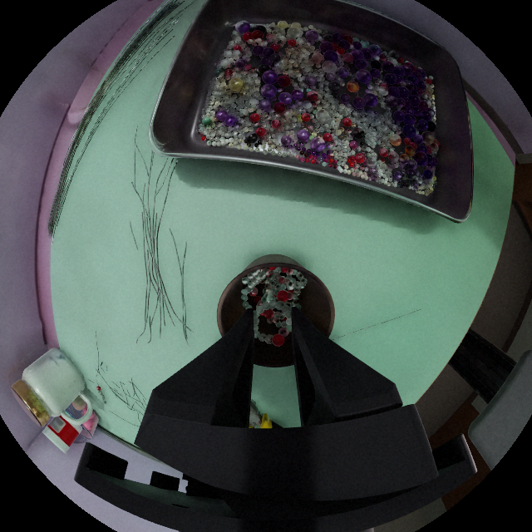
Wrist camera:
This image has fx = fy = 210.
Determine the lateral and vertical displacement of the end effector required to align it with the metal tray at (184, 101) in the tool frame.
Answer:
7.0cm to the left and 13.8cm up
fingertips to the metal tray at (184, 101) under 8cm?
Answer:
no
